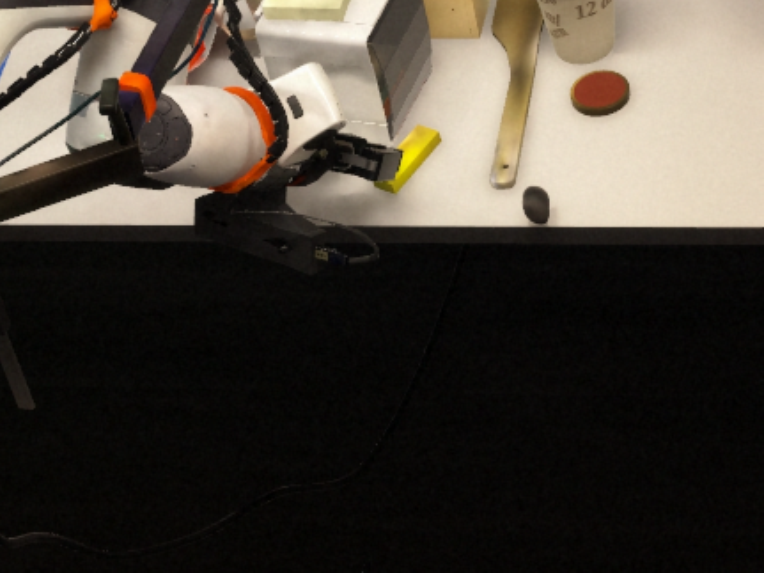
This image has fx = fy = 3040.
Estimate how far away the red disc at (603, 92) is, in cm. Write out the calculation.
Physical size ~ 5.6 cm
Edge pixels: (571, 98), (629, 88)
Apparent size = sqrt((629 - 571)**2 + (98 - 88)**2) = 59 px
Depth = focal length * physical size / apparent size = 3040 * 5.6 / 59 = 288.5 cm
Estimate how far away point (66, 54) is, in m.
2.56
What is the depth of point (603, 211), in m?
2.78
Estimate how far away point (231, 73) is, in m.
3.02
